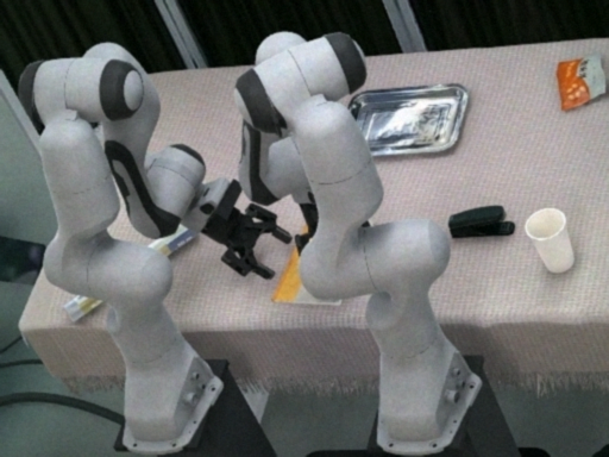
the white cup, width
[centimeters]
Roughly 6 centimetres.

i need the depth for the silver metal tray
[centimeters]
That's 438 centimetres.

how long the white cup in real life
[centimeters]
Around 12 centimetres, longest side.

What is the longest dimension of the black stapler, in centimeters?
Probably 10 centimetres.

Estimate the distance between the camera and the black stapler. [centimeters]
It's 409 centimetres away.

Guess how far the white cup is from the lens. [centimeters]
Depth: 395 centimetres.

